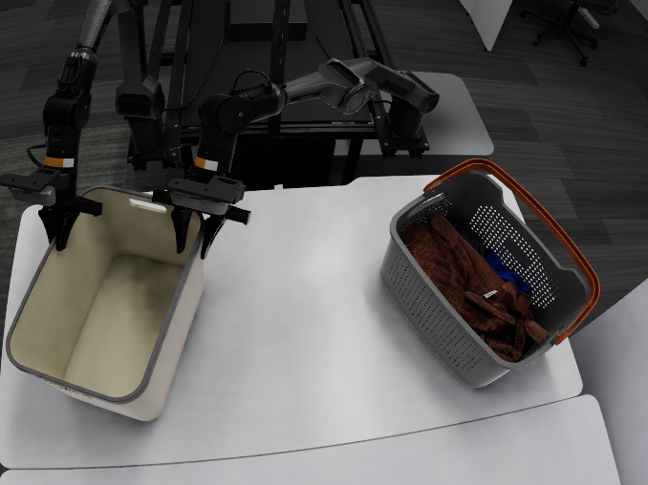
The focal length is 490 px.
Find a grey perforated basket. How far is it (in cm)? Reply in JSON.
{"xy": [460, 186], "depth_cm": 97.1}
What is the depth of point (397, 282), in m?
0.952
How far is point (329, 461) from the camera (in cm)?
83.5
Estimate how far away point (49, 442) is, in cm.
76.9
